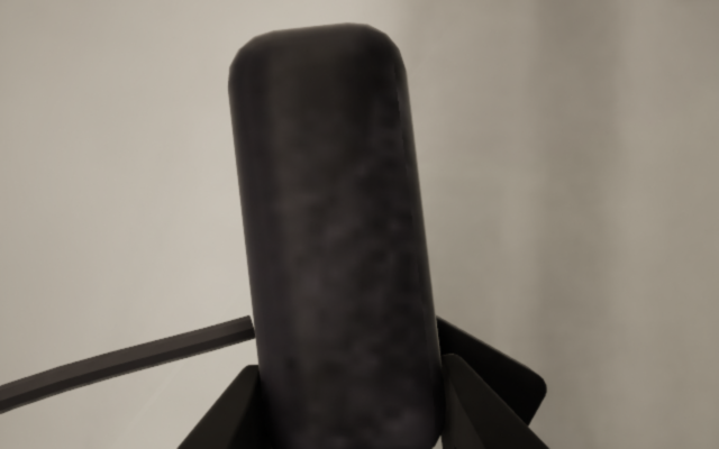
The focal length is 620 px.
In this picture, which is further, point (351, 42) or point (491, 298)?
point (491, 298)

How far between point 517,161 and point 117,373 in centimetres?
22.7

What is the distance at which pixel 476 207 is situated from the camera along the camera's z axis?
0.932ft

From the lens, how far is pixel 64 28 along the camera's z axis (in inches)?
11.98

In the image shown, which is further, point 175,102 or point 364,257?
point 175,102

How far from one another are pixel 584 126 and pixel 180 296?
0.667 feet

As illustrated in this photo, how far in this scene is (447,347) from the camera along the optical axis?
0.385 ft

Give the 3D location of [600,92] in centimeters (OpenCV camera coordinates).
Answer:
(11.6, -6.4, 29.8)

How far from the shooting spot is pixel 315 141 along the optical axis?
0.092 metres

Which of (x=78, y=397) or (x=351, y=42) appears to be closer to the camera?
(x=351, y=42)

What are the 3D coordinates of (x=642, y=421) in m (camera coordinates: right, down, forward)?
(0.120, 0.084, 0.262)

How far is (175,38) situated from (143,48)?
16 millimetres

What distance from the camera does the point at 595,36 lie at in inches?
12.03

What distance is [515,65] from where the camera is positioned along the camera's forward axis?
0.301 metres

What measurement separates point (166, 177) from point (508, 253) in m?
0.160

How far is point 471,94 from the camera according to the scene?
0.298 m

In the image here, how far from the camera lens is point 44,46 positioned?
302mm

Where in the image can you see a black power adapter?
(298, 101)
